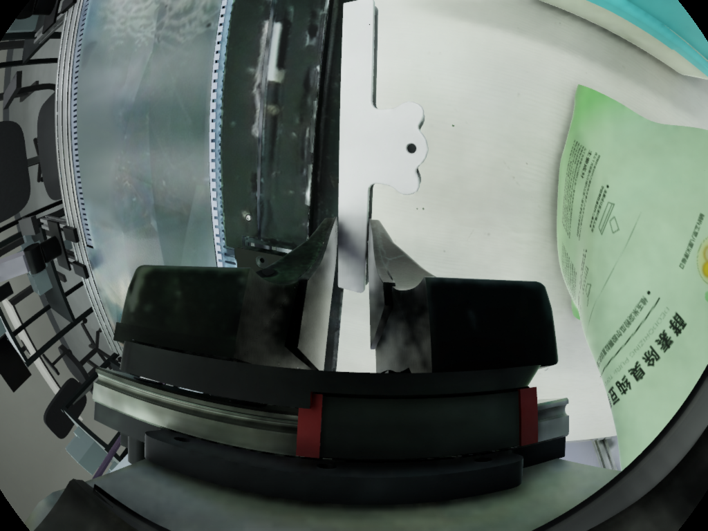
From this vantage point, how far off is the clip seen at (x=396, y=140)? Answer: That's 11.8 centimeters.
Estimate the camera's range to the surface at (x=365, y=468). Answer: About 2.9 centimeters from the camera.
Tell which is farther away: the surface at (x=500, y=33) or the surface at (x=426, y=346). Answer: It would be the surface at (x=500, y=33).
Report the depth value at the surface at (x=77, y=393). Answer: The camera is 84.7 centimeters from the surface at (x=77, y=393).
